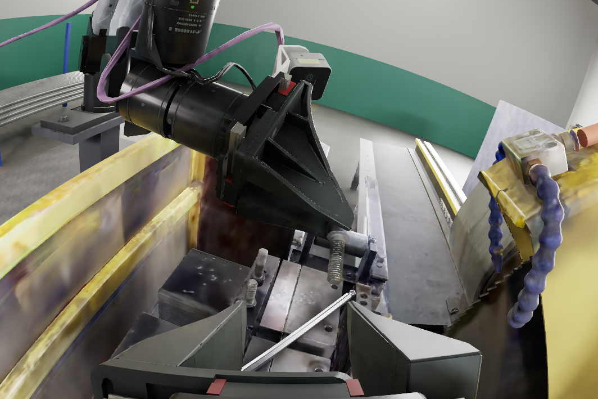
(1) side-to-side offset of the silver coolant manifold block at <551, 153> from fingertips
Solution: Right 17 centimeters
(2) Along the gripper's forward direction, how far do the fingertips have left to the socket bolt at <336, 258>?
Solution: 6 centimeters
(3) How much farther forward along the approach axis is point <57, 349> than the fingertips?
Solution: 16 centimeters
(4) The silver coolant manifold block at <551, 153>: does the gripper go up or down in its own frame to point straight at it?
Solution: Up
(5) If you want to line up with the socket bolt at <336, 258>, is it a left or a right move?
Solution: Right
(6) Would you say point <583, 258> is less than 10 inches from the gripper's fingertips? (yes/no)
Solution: Yes
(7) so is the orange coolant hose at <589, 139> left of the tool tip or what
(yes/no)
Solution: No
